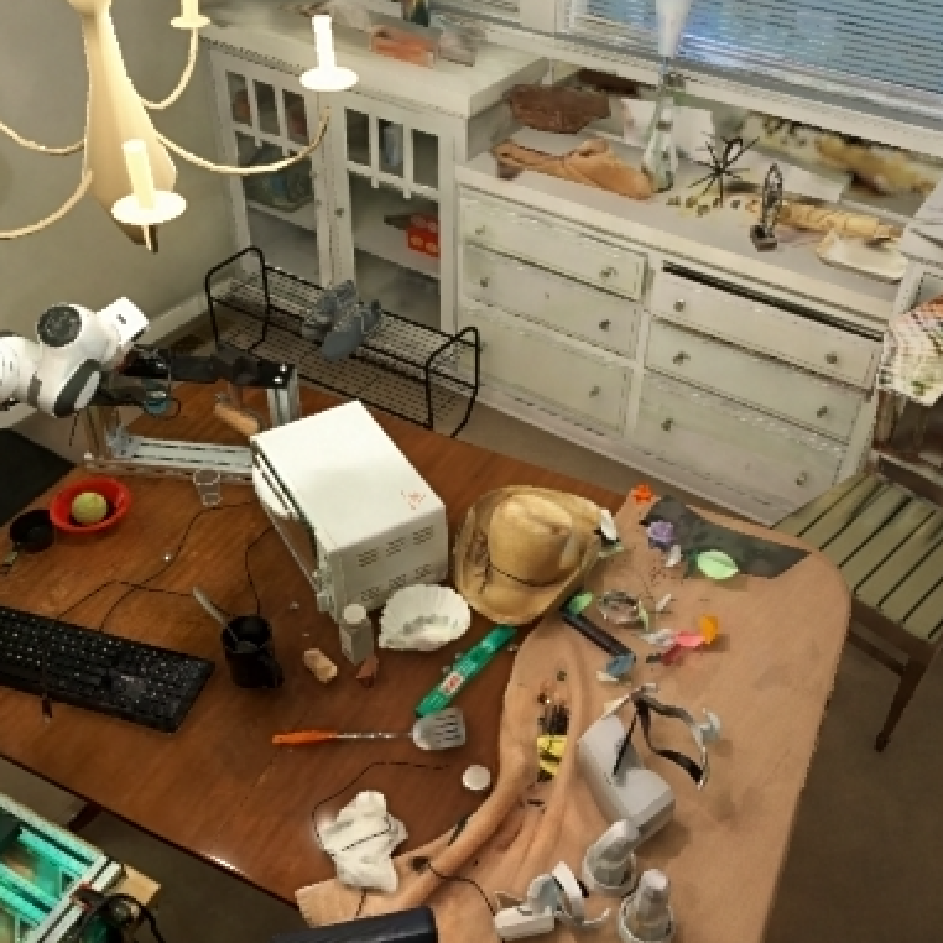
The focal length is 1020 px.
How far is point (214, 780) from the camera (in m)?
1.59
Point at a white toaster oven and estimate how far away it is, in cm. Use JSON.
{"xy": [347, 523], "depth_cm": 174.4}
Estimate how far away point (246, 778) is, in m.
1.59
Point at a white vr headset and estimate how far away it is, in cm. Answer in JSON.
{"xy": [605, 780], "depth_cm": 153.3}
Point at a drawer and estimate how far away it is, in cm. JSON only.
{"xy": [493, 223], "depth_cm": 313.6}
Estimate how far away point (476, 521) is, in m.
1.97
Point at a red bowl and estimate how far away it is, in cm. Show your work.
Position in the image: (63, 508)
Endpoints: (65, 529), (114, 480)
Apparent size = √((114 - 65)² + (529 - 480)²) = 69 px
Physical size ≈ 14.2 cm
Depth = focal length · physical size / apparent size = 1020 · 14.2 / 69 = 209.9 cm
